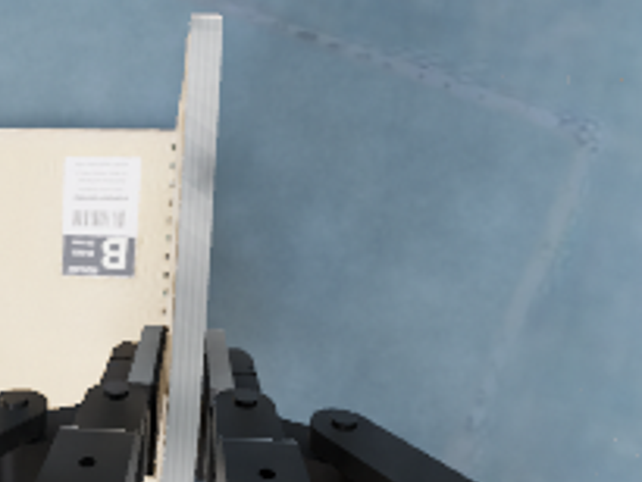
Quick one: depth of the point at [574, 42]? Round it.

about 0.31 metres

Say the depth of the point at [123, 29]. Round it.

about 0.28 metres

Distance of the point at [555, 226] from the lens? Round it.

about 0.31 metres

Can you tell how far the point at [120, 7] is from the camera? Round it.

about 0.28 metres

Which is nearer to us in this shot, the point at [524, 42] or the point at [51, 208]?

the point at [51, 208]

